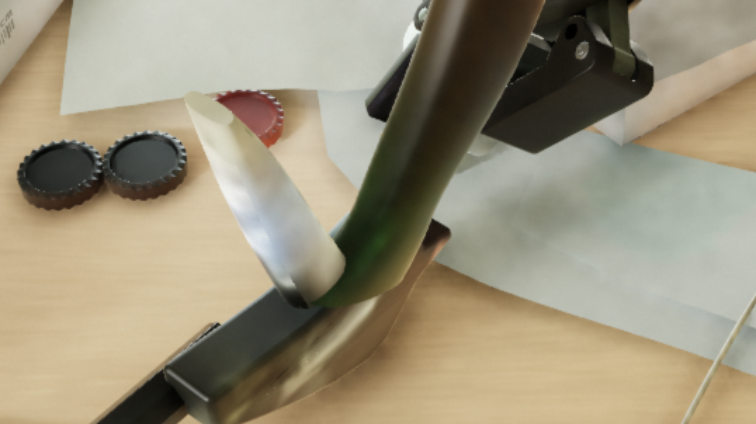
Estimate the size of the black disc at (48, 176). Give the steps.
Actual size ~ 3.1 cm
Edge pixels: (17, 181), (102, 168)
Apparent size = sqrt((102 - 17)**2 + (181 - 168)**2) = 86 px
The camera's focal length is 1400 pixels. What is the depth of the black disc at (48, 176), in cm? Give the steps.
Distance = focal length * actual size / apparent size = 1400 * 3.1 / 86 = 50.5 cm
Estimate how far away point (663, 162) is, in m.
0.519
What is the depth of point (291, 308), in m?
0.410
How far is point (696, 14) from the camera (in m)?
0.551
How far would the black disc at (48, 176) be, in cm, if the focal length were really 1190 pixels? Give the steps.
Distance = focal length * actual size / apparent size = 1190 * 3.1 / 86 = 42.9 cm
